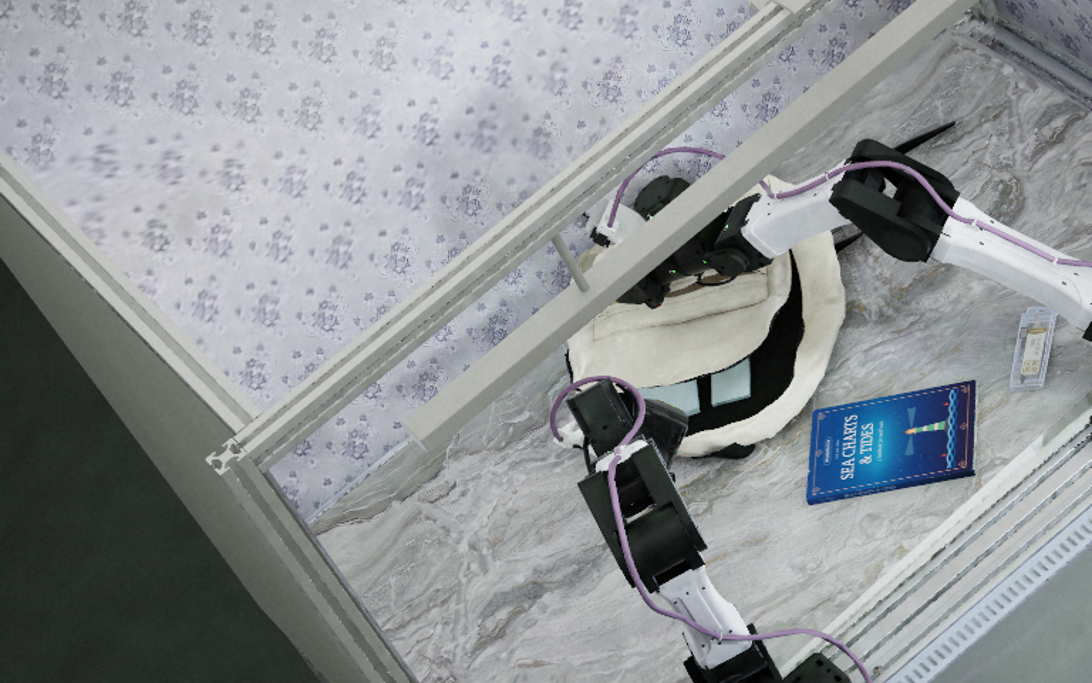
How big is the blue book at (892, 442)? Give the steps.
Actual span ≈ 20.7 cm
Opposite edges: (809, 457), (978, 427)
Apparent span = sqrt((978 - 809)^2 + (457 - 427)^2) = 172 px
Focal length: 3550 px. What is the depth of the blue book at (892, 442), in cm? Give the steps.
Distance from the camera = focal length * actual span / apparent span = 3550 * 20.7 / 172 = 427.2 cm
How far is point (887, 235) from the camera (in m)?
3.970
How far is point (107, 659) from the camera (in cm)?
562.2
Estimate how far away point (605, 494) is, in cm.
366.6
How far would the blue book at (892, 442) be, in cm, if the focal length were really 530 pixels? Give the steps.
Distance from the camera = focal length * actual span / apparent span = 530 * 20.7 / 172 = 63.8 cm
